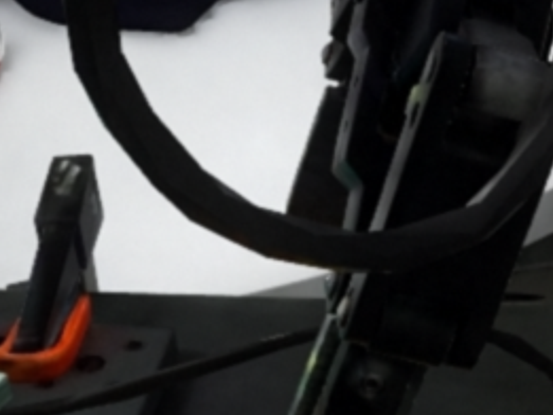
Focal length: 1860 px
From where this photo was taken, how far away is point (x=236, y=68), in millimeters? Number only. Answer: 1017
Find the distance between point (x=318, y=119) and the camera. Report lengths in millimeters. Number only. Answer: 435
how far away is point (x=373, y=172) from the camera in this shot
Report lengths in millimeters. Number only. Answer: 347
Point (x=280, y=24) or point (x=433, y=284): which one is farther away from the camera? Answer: point (x=280, y=24)
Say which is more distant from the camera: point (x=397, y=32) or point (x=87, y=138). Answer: point (x=87, y=138)
